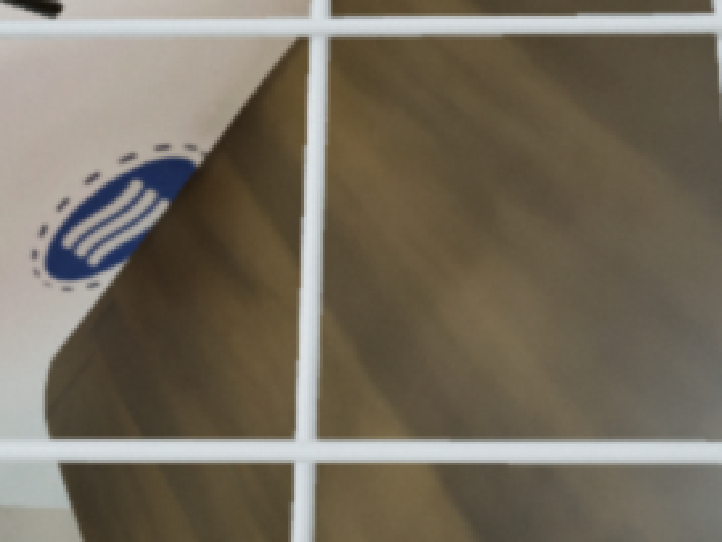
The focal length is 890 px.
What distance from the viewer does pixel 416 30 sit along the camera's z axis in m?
0.105

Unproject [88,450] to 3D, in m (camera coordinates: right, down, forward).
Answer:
(-0.029, 0.019, 0.098)

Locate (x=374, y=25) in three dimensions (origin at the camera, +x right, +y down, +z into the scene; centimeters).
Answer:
(0.2, -3.0, 10.5)

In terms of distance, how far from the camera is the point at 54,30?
0.356 ft

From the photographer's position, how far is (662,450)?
3.64 inches

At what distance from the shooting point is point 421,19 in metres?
0.105

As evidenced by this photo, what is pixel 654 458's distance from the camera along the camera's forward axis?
9.3 centimetres

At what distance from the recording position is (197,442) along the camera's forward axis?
0.097 meters

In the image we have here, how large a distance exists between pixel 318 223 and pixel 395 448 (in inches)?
1.06

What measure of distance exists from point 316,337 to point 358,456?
14 millimetres

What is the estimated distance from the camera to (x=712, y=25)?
10.1 centimetres

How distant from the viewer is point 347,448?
0.313ft

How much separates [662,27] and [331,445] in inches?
2.43

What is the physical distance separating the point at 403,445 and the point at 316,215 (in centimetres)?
2.8
